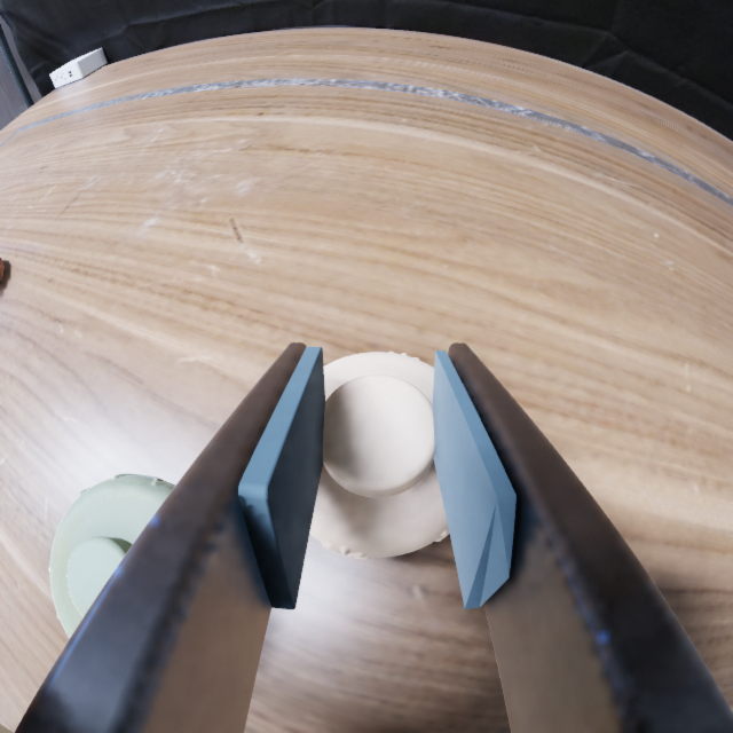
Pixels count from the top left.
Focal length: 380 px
1. Is it the spot at column 364, row 24 or the white power socket box at column 86, row 64 that's closer to the camera?
The spot at column 364, row 24
2. Q: distance between the white power socket box at column 86, row 64 and the spot at column 158, row 333, in cm?
Approx. 86cm
3. Quick one: the spot at column 715, row 388 nearer the lens than the spot at column 156, row 504?
No
4. For this image, is the camera closer to the spot at column 158, row 333 or not, when compared with the spot at column 431, row 714?
No
5. Where along the depth axis is the spot at column 238, row 337, counting from the camera, in cm?
Approx. 13cm
6. Judge whether the spot at column 105, row 368 lies more than 24cm away from the camera.
No
7. distance the spot at column 364, row 24 and the spot at column 715, row 388
I need it in cm.
Approx. 58cm
